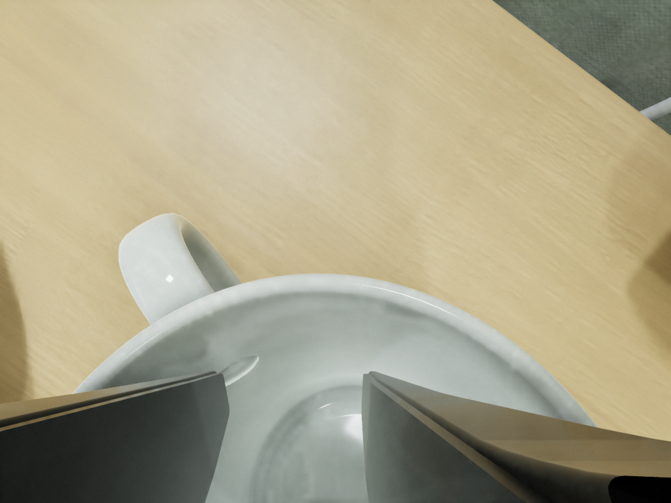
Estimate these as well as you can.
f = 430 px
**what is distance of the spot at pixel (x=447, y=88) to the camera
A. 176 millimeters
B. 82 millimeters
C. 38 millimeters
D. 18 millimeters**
A

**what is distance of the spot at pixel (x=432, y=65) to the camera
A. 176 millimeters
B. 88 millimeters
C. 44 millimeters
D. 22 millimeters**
A

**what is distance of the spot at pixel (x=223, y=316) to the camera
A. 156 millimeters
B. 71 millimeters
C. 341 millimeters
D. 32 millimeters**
B

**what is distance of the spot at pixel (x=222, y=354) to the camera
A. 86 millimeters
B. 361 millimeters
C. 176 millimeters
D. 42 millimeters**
A

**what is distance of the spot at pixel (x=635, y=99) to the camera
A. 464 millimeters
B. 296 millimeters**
B

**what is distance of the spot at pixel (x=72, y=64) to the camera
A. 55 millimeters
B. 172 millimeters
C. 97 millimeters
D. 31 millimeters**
B

